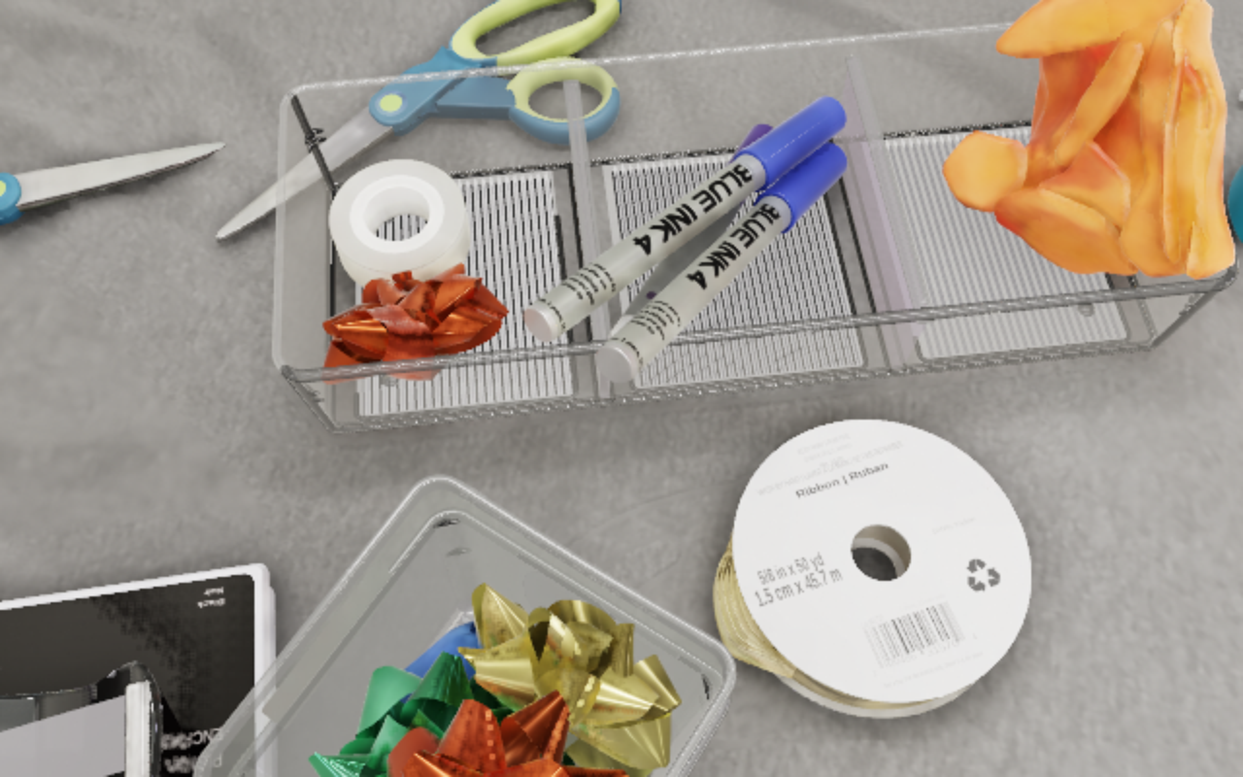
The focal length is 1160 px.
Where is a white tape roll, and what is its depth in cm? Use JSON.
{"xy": [373, 204], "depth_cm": 45.9}
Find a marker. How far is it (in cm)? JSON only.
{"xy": [573, 304], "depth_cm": 38.3}
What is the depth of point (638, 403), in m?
0.438
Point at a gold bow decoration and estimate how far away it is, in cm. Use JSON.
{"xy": [566, 641], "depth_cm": 29.6}
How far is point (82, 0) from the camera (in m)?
0.536
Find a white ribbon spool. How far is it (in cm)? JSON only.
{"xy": [873, 634], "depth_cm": 37.4}
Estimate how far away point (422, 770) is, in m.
0.269
